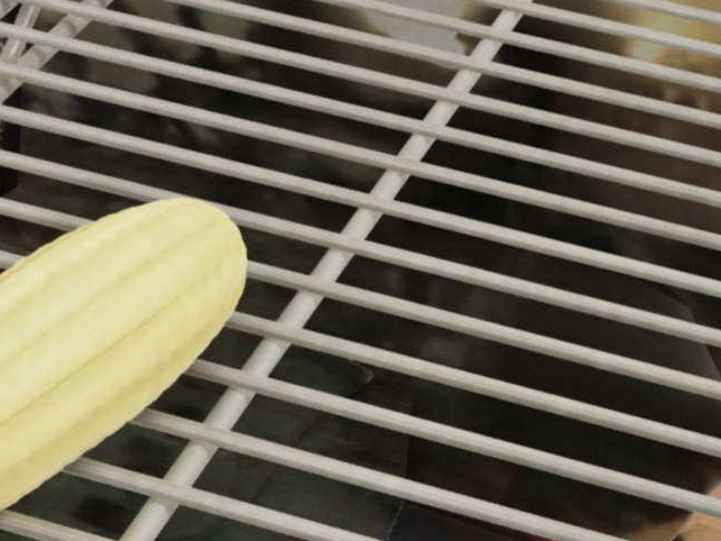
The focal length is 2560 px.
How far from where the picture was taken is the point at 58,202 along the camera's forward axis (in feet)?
4.30

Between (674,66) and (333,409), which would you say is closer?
(333,409)

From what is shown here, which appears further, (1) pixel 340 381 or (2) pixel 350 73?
(1) pixel 340 381

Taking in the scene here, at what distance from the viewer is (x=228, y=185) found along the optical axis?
1.34 metres

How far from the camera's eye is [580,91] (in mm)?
609

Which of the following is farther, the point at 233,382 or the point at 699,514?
the point at 699,514

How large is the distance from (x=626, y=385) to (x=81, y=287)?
78.7 centimetres

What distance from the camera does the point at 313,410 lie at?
3.669 feet

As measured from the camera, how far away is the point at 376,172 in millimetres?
1324

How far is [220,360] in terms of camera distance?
1.13 metres

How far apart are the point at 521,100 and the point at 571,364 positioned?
0.15m

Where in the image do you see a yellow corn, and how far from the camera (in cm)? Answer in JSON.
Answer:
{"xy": [5, 394], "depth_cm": 42.3}

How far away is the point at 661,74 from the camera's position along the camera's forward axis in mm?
623

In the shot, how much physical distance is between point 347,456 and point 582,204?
551mm

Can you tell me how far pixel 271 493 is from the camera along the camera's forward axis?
1.06m

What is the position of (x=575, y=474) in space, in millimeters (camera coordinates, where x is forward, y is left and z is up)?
(466, -39, -37)

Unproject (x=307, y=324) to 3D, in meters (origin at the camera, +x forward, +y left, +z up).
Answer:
(1.220, 0.025, -0.026)

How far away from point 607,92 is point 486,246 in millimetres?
701
